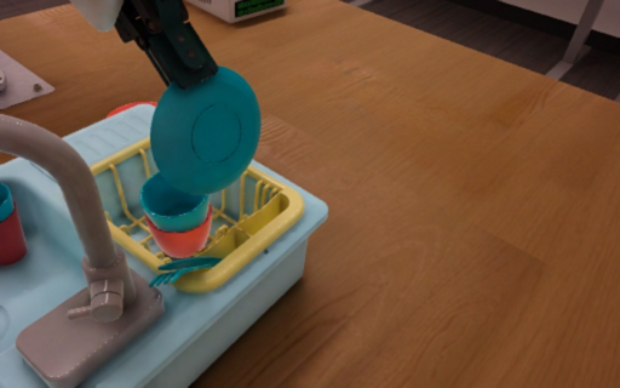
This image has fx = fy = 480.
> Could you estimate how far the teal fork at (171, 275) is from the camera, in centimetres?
approx. 33.3 cm
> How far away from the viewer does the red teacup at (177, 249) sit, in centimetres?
approx. 43.2 cm
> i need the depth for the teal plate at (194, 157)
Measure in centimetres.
approx. 35.2 cm
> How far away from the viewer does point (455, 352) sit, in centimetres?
approx. 45.2 cm
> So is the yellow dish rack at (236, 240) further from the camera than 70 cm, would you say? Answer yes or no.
no
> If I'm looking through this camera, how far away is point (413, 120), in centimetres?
approx. 75.7 cm
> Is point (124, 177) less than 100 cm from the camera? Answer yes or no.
yes
